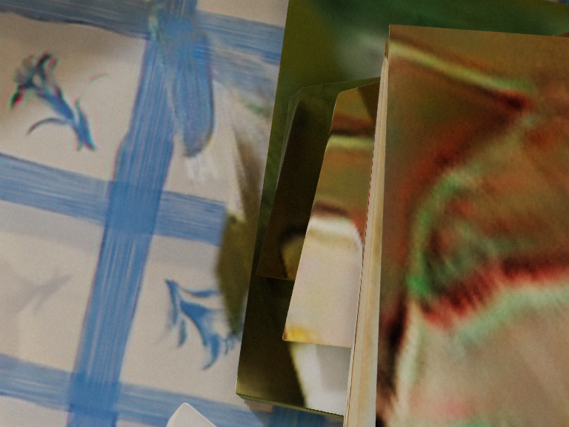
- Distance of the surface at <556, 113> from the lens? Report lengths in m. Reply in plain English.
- Roughly 1.21 m from the viewpoint.
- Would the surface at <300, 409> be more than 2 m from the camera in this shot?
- No.
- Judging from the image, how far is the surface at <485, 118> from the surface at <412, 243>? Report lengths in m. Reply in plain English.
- Around 0.08 m, point to point.
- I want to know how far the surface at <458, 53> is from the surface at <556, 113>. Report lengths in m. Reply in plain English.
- approx 0.06 m
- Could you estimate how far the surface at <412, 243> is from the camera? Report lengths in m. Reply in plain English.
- 1.20 m, roughly.
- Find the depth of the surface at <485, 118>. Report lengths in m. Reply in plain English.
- 1.21 m or so.
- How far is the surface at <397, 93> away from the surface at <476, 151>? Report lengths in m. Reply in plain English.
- Approximately 0.05 m.
